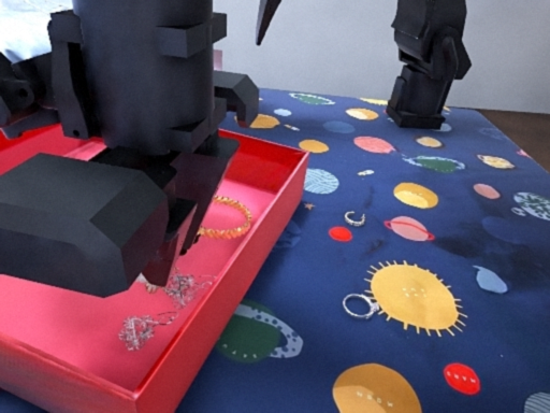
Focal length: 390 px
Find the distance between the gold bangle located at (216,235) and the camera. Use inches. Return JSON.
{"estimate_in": 11.5}
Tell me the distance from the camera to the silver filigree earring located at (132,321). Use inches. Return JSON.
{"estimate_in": 9.1}
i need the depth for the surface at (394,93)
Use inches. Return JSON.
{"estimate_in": 21.6}
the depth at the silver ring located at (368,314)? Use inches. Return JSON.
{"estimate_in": 10.1}
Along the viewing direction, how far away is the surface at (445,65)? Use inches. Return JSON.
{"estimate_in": 19.1}
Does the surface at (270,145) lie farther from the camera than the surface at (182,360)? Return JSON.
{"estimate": true}
